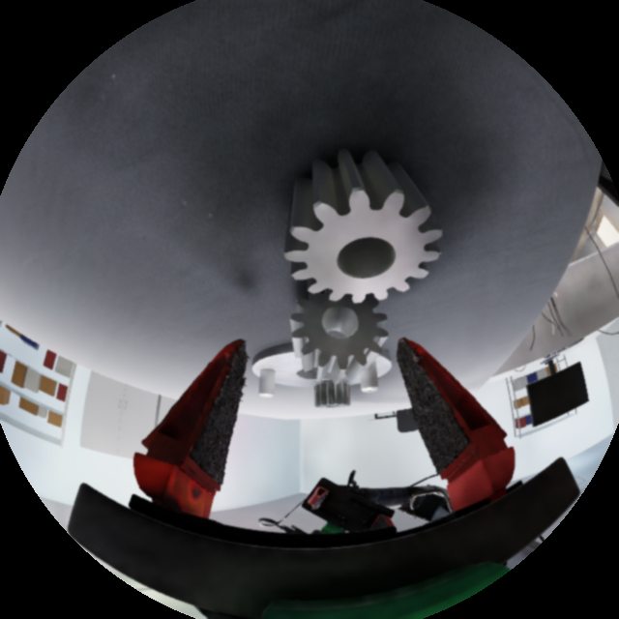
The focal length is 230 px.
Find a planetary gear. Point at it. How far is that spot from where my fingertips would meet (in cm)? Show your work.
Where the fingertips would meet: at (324, 359), depth ≈ 10.0 cm
Planetary gear: at (338, 349), depth ≈ 8.8 cm
Ahead = object depth − fingertip depth = 8.8 − 10.0 = -1.2 cm
Right of the fingertips ≈ 0.5 cm
Down from the fingertips ≈ -0.7 cm
Total distance = √(ahead² + right² + down²) = √((-1.2)² + 0.5² + (-0.7)²) = 1.5 cm
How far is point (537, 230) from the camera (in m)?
0.064
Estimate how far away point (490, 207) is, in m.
0.062
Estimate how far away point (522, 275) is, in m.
0.093
